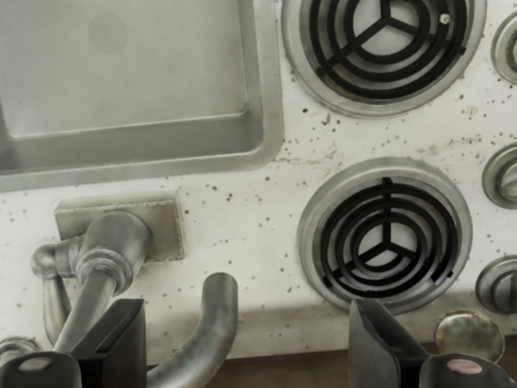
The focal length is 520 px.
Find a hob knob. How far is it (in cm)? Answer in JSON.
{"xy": [512, 299], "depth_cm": 40.4}
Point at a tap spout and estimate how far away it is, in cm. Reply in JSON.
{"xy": [190, 359], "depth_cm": 22.2}
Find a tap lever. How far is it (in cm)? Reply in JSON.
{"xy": [55, 317], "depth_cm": 35.8}
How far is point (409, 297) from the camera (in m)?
0.415
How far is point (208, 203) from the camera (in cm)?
39.3
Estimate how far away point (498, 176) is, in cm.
38.0
